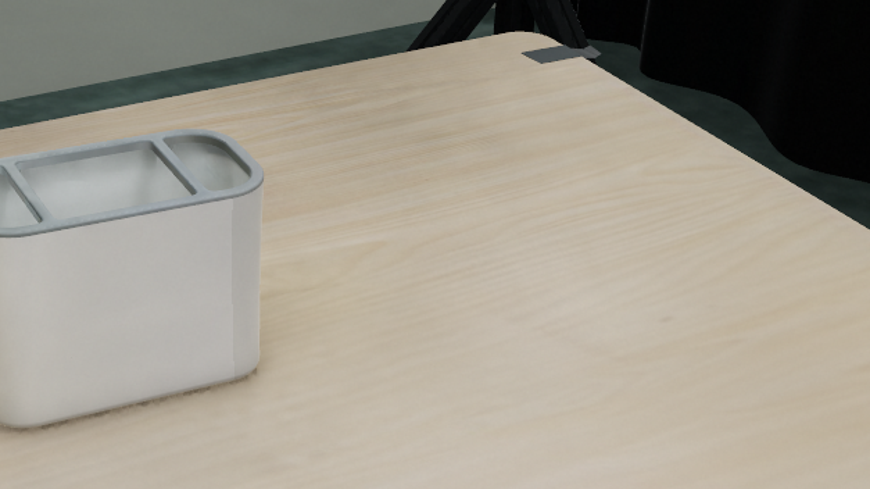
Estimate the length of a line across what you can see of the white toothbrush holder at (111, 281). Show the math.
Actual size ~ 13.2 cm
Edges: (93, 143), (135, 403)
Size in the image = sqrt((135 - 93)**2 + (403 - 143)**2) = 263 px
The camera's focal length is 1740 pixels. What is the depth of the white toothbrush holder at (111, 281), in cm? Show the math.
Distance from the camera = focal length * actual size / size in the image = 1740 * 13.2 / 263 = 87.3 cm
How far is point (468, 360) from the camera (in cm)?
93.9
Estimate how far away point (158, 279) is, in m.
0.845
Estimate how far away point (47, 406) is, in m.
0.853
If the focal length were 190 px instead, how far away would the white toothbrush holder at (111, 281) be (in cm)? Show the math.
Distance from the camera = focal length * actual size / size in the image = 190 * 13.2 / 263 = 9.5 cm
